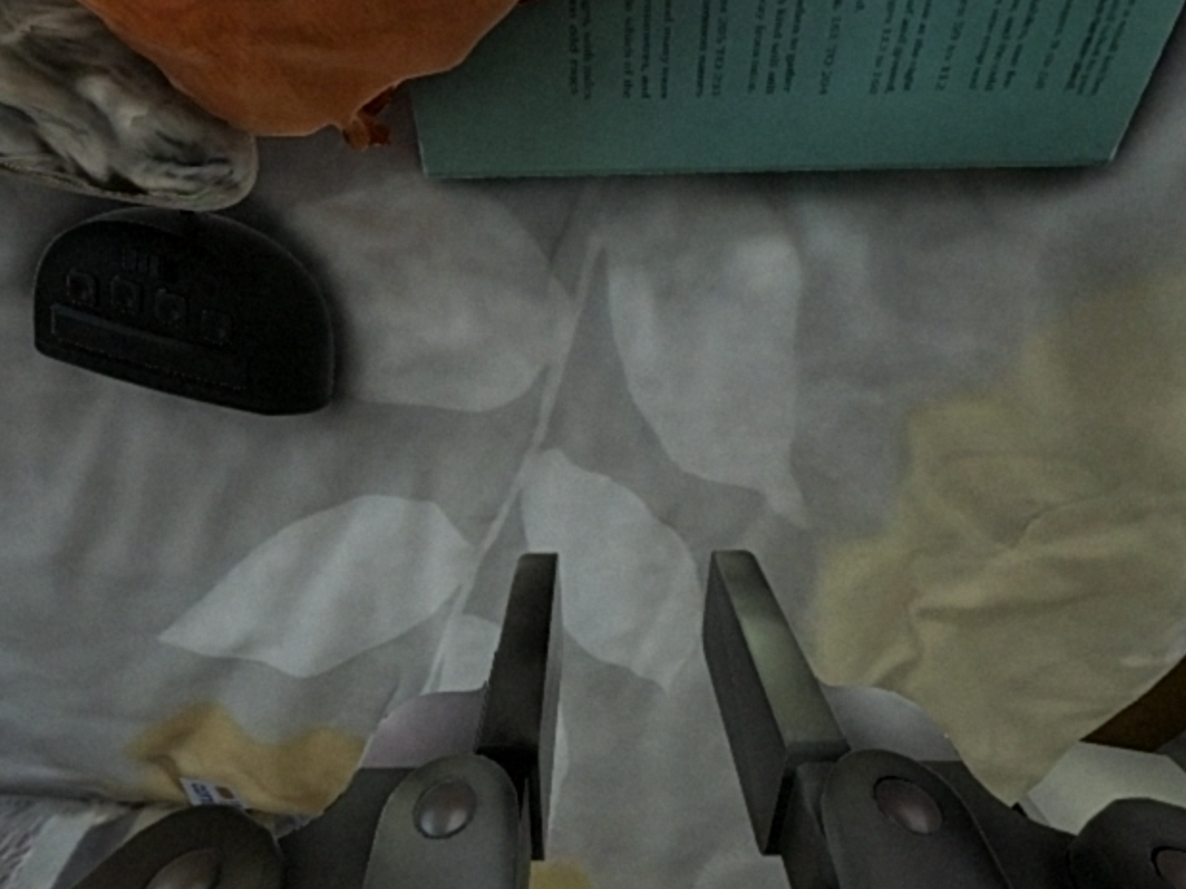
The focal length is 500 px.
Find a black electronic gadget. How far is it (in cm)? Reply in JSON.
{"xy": [104, 290], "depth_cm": 18.1}
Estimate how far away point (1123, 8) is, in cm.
15.3
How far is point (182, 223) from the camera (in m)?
0.185
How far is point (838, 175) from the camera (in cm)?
18.7
